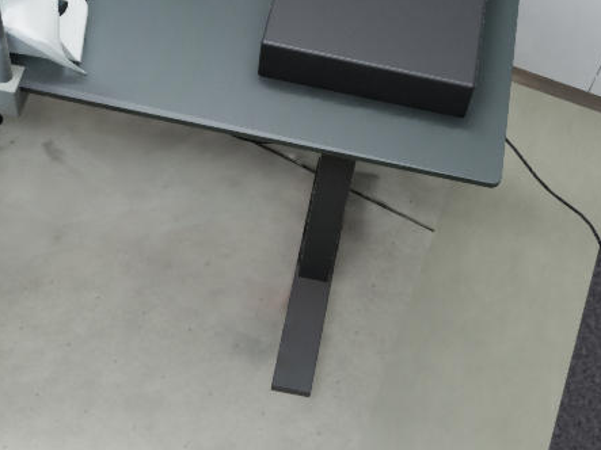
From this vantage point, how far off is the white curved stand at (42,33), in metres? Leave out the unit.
1.79
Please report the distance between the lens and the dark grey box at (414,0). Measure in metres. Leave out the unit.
1.89
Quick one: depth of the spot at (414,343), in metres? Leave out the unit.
2.74
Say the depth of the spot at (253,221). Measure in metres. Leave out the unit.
2.85
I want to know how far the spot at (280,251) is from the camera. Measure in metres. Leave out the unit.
2.82
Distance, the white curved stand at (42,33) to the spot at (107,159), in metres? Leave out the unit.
1.13
